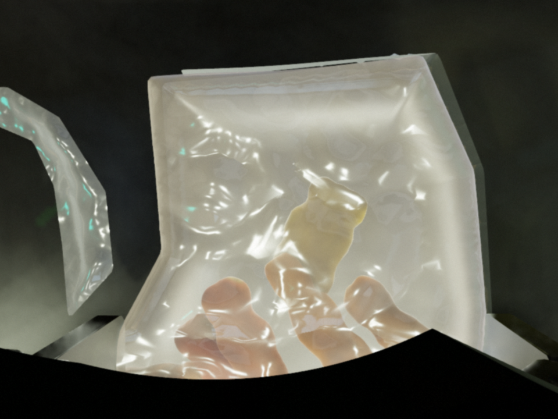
**Question:** distance from the point at <2, 210> to the point at <52, 10>?
[A] 5.3 centimeters [B] 0.5 centimeters [C] 2.5 centimeters [D] 1.2 centimeters
**Answer:** [A]

**Question:** Which is nearer in depth, the point at <547, 386> or the point at <142, 142>?
[A] the point at <547, 386> [B] the point at <142, 142>
**Answer:** [A]

**Question:** Not the pixel distance, the real one: how far is the point at <489, 328> from the point at <547, 386>?
[A] 6.2 centimeters [B] 11.8 centimeters
**Answer:** [B]

